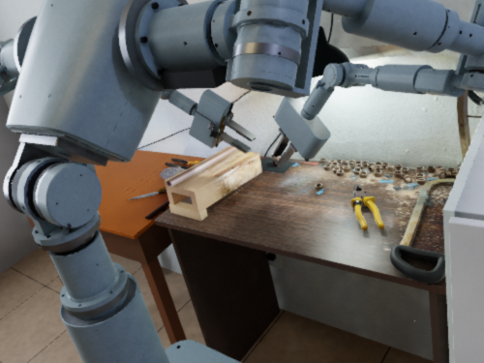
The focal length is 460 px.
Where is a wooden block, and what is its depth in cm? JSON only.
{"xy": [219, 173], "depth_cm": 138.9}
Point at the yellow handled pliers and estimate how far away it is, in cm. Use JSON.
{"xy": [357, 194], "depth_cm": 121.3}
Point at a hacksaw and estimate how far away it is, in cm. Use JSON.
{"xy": [424, 257], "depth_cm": 94.4}
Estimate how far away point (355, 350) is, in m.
1.693
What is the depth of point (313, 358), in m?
1.711
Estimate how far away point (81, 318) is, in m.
0.882
